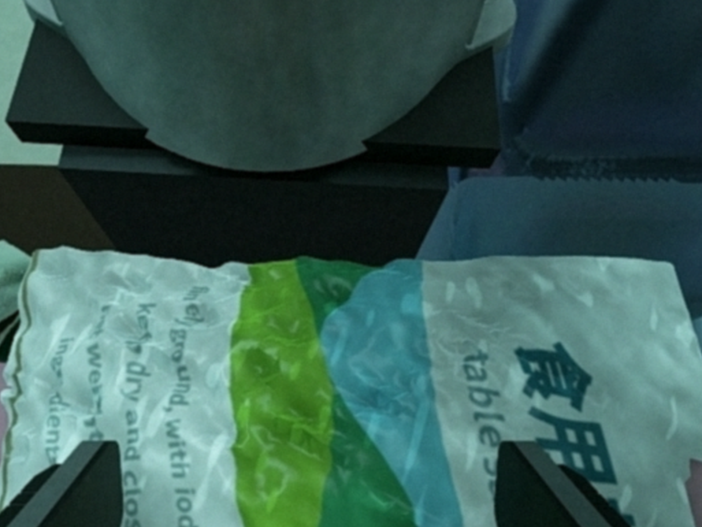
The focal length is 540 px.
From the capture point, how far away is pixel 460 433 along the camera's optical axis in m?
0.145

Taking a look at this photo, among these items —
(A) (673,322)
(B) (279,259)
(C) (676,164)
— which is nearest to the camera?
(A) (673,322)

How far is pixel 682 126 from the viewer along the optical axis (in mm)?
358

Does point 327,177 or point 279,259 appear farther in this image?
point 279,259

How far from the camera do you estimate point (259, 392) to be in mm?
141

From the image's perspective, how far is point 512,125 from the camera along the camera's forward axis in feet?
1.204

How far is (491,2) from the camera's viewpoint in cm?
21.4

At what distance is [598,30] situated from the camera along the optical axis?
288mm

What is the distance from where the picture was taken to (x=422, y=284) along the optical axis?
17.1 cm

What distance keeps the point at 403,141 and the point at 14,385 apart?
14.6 cm

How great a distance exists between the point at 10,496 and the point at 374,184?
0.148 metres

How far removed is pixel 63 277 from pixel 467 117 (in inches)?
5.77

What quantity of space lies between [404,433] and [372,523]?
0.024 metres

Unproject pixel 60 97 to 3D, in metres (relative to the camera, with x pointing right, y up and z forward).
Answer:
(-0.102, 0.058, 0.185)

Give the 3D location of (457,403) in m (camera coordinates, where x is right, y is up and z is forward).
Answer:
(0.029, -0.038, 0.148)

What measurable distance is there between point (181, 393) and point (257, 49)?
96 mm

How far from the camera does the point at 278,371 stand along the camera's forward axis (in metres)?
0.144

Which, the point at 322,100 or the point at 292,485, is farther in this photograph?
the point at 322,100

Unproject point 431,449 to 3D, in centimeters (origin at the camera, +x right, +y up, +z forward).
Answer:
(2.1, -4.9, 14.2)

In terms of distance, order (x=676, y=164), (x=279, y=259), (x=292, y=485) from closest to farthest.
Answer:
(x=292, y=485)
(x=279, y=259)
(x=676, y=164)

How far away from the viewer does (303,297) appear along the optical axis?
6.35 inches

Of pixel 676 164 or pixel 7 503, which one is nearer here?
pixel 7 503

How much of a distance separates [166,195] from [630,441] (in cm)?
17.4
